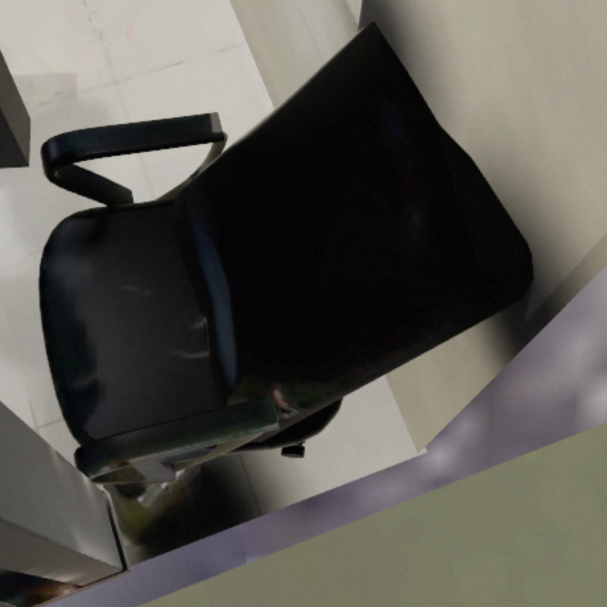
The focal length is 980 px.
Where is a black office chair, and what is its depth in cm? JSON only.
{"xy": [325, 255], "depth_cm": 155.1}
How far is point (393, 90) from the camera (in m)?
1.434
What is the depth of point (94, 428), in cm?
177.0
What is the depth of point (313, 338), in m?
1.554
